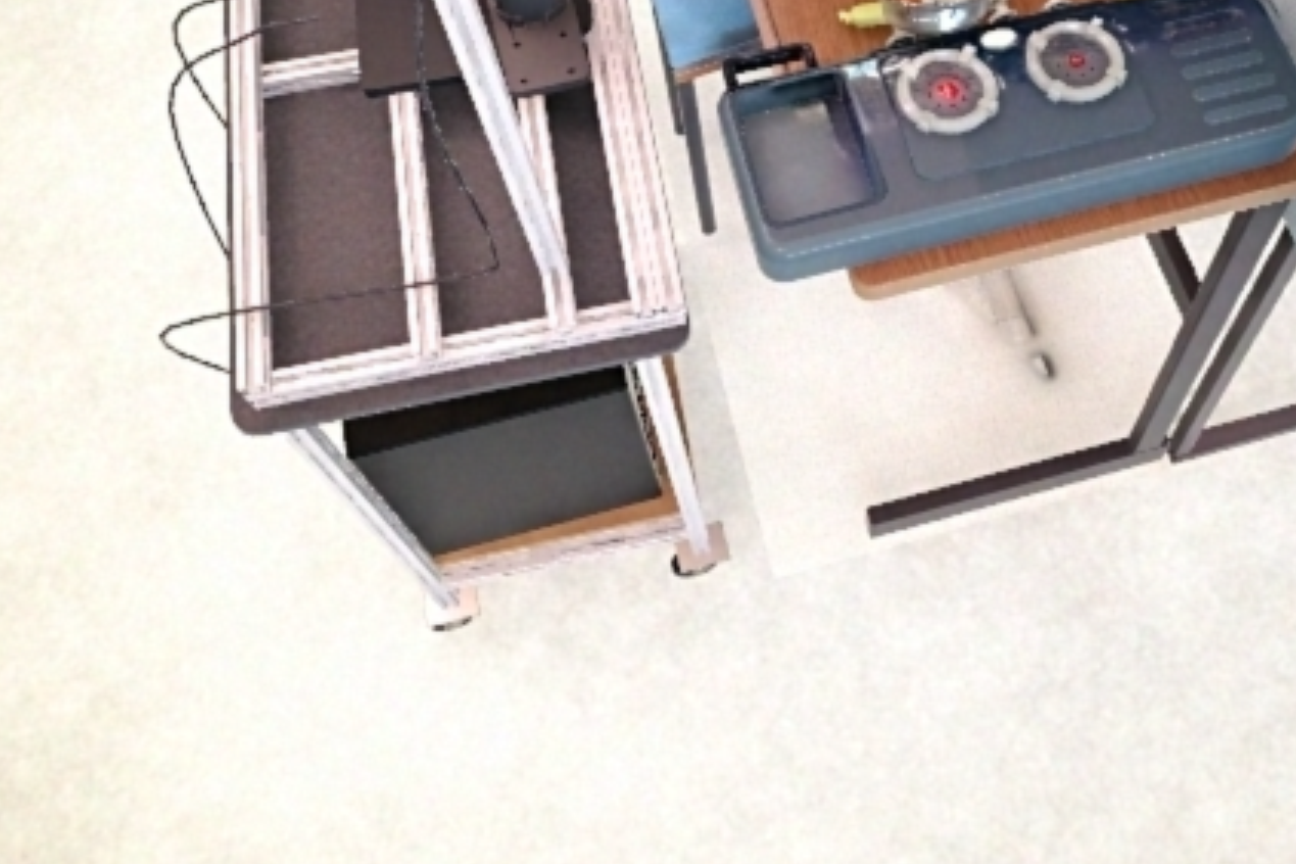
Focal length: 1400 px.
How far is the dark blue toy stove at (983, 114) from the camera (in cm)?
116.0
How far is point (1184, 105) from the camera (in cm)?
113.2
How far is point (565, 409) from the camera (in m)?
1.298
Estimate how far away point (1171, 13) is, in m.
1.177
